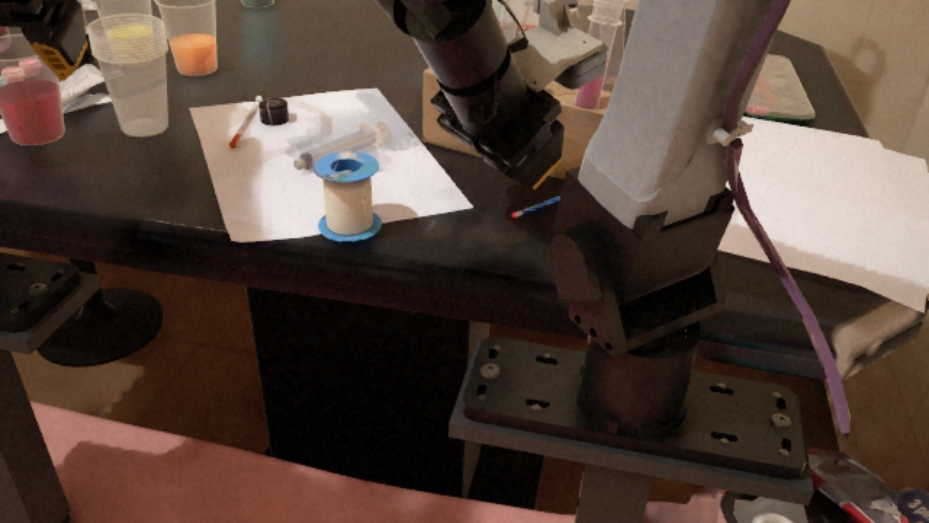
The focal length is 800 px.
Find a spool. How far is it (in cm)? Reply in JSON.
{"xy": [337, 220], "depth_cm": 67.1}
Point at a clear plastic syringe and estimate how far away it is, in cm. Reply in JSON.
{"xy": [372, 134], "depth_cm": 81.3}
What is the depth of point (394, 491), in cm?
79.6
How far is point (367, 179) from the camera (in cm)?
66.1
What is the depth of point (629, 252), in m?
0.40
